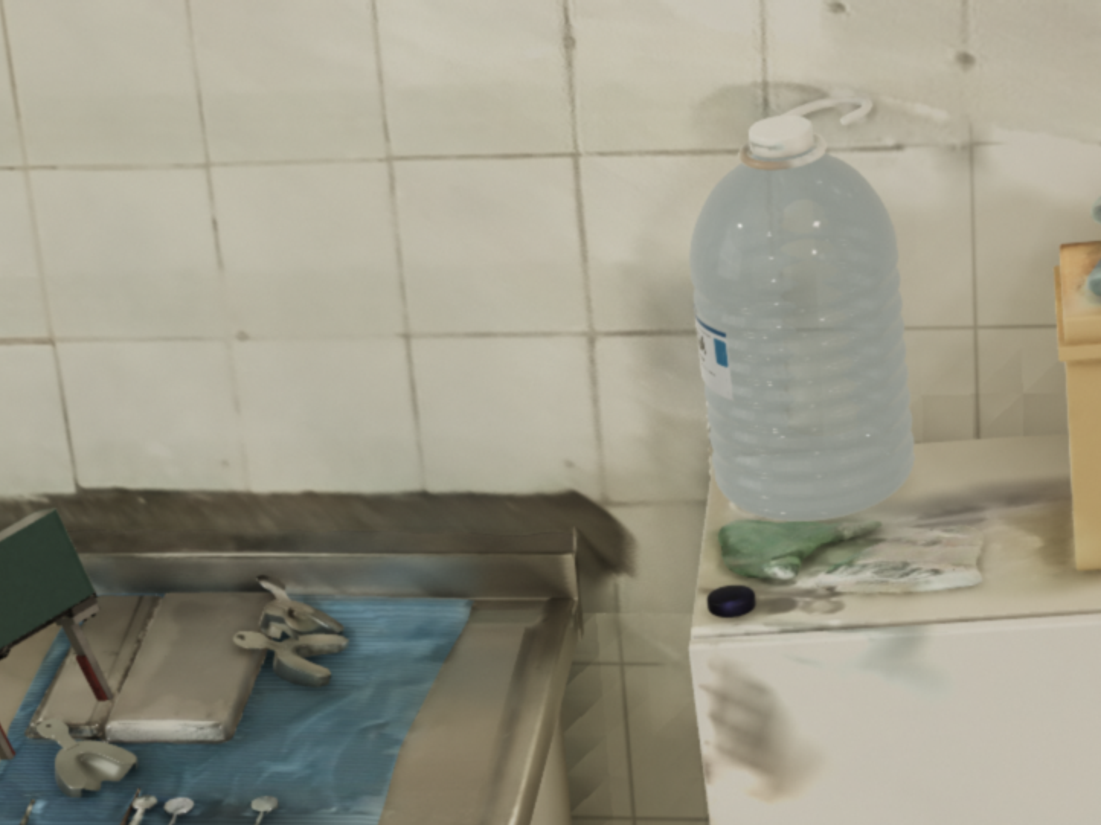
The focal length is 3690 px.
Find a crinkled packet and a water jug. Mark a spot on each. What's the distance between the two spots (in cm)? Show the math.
Crinkled packet: at (940, 548), depth ≈ 280.7 cm
Water jug: at (821, 339), depth ≈ 279.2 cm
Offset across the image ≈ 18.2 cm
Depth offset = 280.7 - 279.2 = 1.5 cm
Total distance = √(offset across the image² + depth offset²) = √(18.2² + 1.5²) = 18.3 cm
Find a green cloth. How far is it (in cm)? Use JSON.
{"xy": [743, 548], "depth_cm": 285.0}
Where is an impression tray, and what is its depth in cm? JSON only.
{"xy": [87, 761], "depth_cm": 294.6}
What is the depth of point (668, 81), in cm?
287.0
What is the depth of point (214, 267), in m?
3.030
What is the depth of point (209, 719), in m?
2.971
